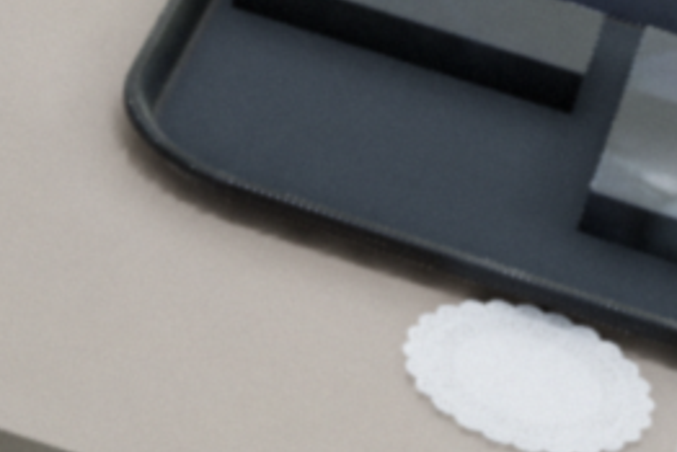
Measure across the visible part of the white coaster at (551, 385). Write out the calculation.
Actual span ≈ 9.5 cm
Opposite edges: (408, 342), (648, 414)
Apparent span = √((648 - 408)² + (414 - 342)²) = 251 px
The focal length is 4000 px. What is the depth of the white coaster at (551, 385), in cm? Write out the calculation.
Depth = focal length × actual span / apparent span = 4000 × 9.5 / 251 = 151.4 cm
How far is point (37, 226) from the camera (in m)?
1.545
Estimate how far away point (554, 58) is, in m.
1.680
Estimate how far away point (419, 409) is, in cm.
149.5
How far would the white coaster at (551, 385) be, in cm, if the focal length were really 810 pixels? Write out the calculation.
Depth = focal length × actual span / apparent span = 810 × 9.5 / 251 = 30.7 cm
